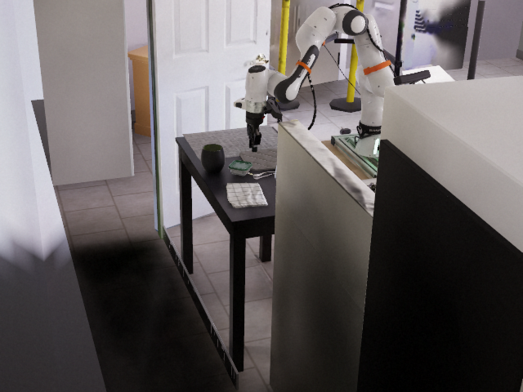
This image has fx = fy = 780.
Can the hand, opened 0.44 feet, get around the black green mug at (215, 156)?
yep
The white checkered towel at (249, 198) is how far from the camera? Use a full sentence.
Looking through the camera, the white checkered towel at (249, 198) is about 10.3 feet away.
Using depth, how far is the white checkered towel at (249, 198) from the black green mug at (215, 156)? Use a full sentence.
A straight line from the white checkered towel at (249, 198) to the black green mug at (215, 156) would be 0.9 feet long.
